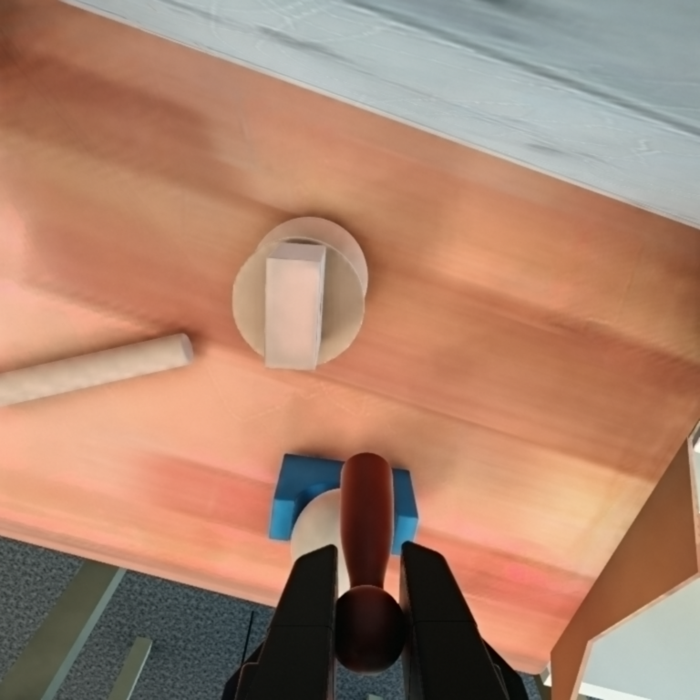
Could you tell me how far apart the spot at column 276, row 285 and the spot at column 373, row 495 really are in m? Digits only.
Answer:
0.065
Not the pixel distance, the real one: how far is the spot at column 355, row 263 from the dark red wooden pin @ column 376, row 644 in m? Digits only.
Answer:
0.120
The spot at column 56, row 586 from the white block @ column 286, row 342, distance in m? Digits only.
Answer:
1.048
The white block @ column 286, row 342: less than 0.052 metres from camera?
Answer:
no
The dark red wooden pin @ column 376, row 644 closer than 0.06 metres to the lens?
Answer:
no
depth of the spot at column 116, row 649
Give it in m. Digits only.
Answer:
0.976
